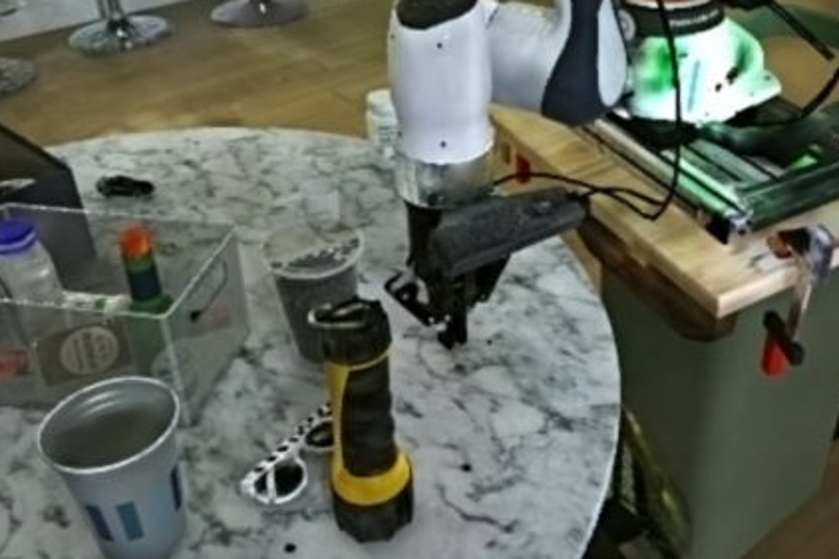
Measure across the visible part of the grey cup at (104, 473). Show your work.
True size ≈ 8.3 cm
Opposite edges: (61, 477), (180, 468)
Size in the image = √((180 - 61)² + (477 - 468)²) = 119 px
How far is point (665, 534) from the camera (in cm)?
148.2
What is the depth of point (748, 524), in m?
1.510
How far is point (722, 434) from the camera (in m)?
1.305
